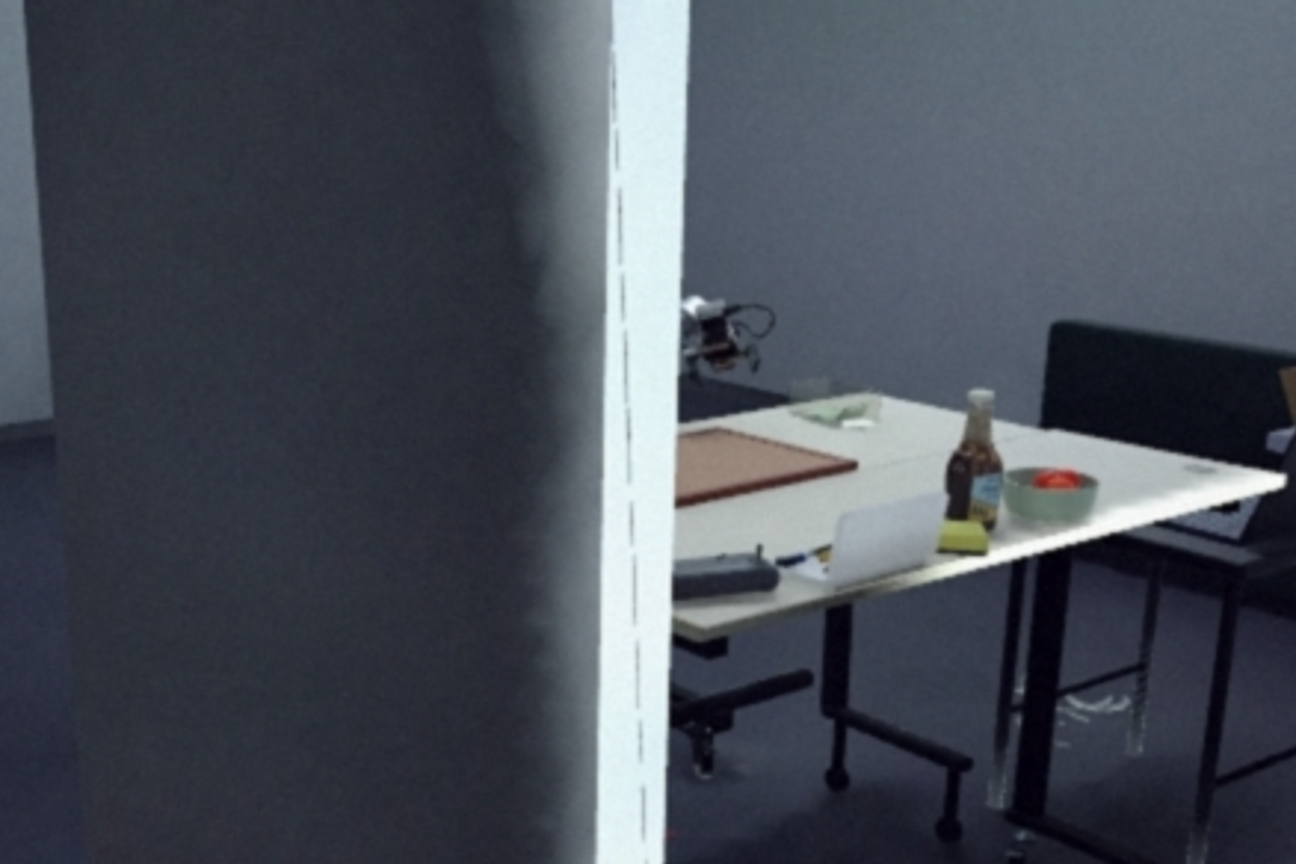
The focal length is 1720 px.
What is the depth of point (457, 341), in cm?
179.3
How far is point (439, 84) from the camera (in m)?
1.722
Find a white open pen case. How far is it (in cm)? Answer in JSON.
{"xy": [909, 531], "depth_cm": 213.4}
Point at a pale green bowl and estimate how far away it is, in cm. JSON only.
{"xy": [1084, 495], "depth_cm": 232.7}
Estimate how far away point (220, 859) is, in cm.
204.8
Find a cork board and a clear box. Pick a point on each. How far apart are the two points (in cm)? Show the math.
Cork board: at (773, 466), depth ≈ 264.4 cm
Clear box: at (841, 409), depth ≈ 293.5 cm
Offset in the image plane ≈ 20.7 cm
Depth offset = 293.5 - 264.4 = 29.1 cm
Straight-line distance = √(offset in the image plane² + depth offset²) = √(20.7² + 29.1²) = 35.7 cm
